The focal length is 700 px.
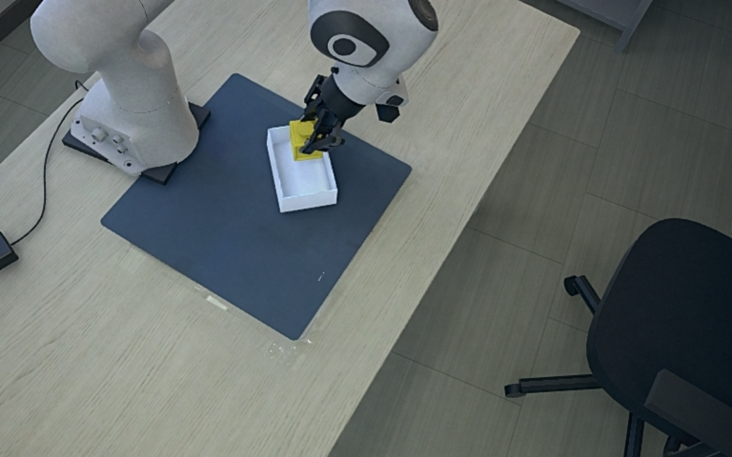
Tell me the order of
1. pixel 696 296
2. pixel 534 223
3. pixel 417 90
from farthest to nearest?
1. pixel 534 223
2. pixel 696 296
3. pixel 417 90

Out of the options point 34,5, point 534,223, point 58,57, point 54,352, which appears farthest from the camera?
point 34,5

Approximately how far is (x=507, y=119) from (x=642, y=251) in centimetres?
46.7

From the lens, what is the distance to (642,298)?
1.500 meters

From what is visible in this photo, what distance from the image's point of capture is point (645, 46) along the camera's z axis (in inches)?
98.13

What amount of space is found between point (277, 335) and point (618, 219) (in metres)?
1.387

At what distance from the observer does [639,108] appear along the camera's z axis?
7.743 ft

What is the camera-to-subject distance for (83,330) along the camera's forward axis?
3.626 ft

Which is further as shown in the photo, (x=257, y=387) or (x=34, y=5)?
(x=34, y=5)

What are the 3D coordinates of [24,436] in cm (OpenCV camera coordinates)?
(-49.9, 30.4, 102.6)

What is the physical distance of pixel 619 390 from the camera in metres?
1.410

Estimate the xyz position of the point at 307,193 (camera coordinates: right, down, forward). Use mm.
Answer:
(-104, -62, 1249)

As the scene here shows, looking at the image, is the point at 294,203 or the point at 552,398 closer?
the point at 294,203

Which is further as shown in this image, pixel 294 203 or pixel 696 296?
pixel 696 296

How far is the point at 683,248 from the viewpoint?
5.134 feet

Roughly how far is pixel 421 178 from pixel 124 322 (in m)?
0.569

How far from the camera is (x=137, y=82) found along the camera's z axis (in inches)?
41.42

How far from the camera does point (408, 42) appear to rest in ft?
3.214

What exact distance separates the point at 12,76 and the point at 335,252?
1.551 meters

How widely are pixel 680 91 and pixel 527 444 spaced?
1.357 meters

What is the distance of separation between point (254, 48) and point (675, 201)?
1.463 metres

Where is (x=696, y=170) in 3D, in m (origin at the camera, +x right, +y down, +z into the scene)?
(1.063, -0.186, 2.260)

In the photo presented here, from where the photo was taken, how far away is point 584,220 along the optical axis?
7.020 ft
